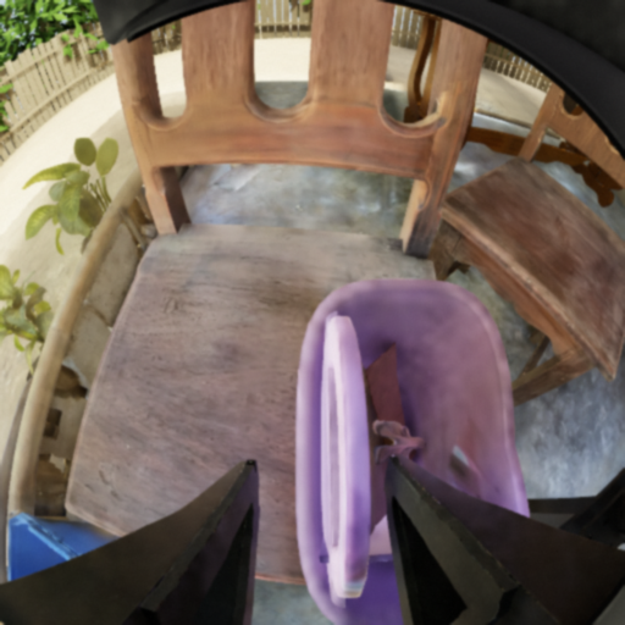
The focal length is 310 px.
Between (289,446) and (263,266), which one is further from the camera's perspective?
(263,266)

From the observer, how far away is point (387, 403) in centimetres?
23.8

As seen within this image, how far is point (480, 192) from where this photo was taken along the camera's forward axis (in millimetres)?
485

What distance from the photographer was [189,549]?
37mm

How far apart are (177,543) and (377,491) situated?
20.0 cm

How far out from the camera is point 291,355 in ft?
1.079

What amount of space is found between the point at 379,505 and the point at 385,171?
0.330 meters

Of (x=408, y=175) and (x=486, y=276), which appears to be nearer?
(x=408, y=175)

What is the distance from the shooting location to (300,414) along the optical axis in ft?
0.483

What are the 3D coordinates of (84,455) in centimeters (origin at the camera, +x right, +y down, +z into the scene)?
(-26.3, 16.6, 25.7)

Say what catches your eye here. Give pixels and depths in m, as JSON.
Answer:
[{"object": "flat brown strip", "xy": [385, 404], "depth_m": 0.235}, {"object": "crumpled brown scrap", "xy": [394, 430], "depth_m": 0.245}]

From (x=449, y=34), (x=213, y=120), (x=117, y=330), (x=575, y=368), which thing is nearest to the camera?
(x=449, y=34)

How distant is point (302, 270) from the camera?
38.6 cm

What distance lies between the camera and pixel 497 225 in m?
0.442

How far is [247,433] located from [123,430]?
14.5cm

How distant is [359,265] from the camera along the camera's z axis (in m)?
0.392

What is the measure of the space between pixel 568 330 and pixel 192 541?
1.746ft

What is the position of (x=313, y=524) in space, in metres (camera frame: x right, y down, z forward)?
(0.000, 0.101, 0.121)
